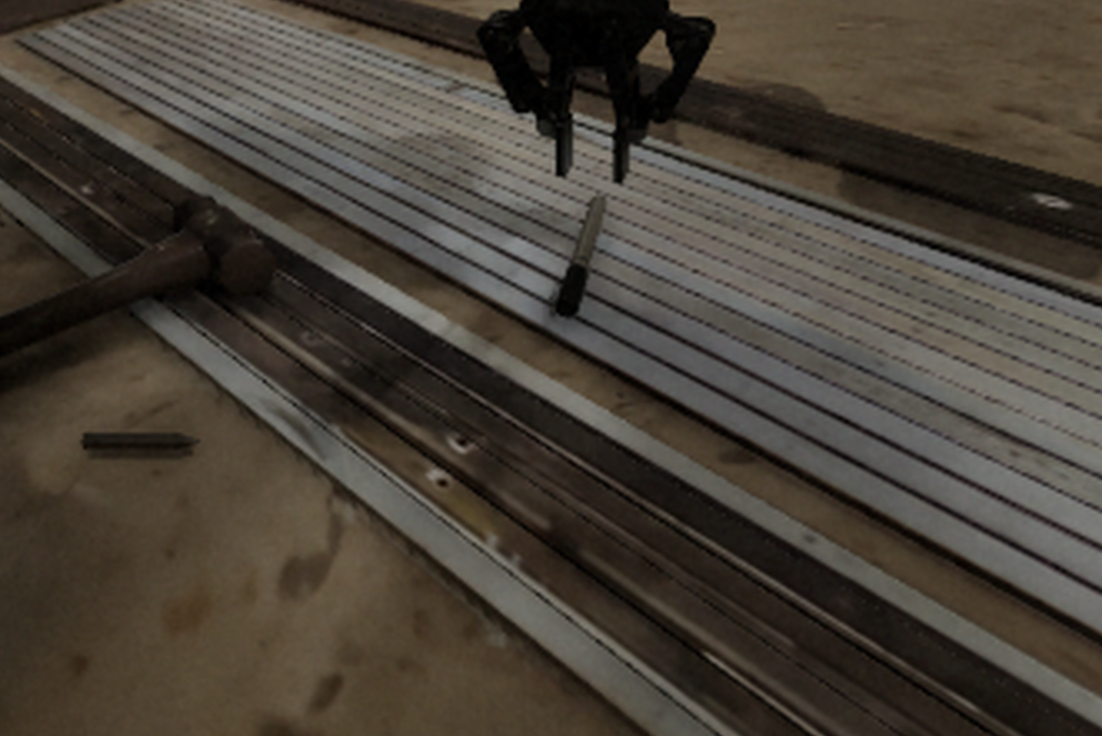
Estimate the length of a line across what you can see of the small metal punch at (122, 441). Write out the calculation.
Physical size: about 6.6 cm
Edge pixels: (79, 441), (198, 441)
Size in pixels = 198 - 79 = 119 px
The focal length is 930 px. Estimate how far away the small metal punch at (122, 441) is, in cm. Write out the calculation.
Distance = focal length * physical size / size in pixels = 930 * 6.6 / 119 = 51.6 cm
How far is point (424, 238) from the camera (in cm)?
66.4
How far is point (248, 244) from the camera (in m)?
0.59
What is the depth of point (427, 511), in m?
0.45
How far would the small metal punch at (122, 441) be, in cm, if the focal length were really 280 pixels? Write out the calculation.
Distance = focal length * physical size / size in pixels = 280 * 6.6 / 119 = 15.5 cm
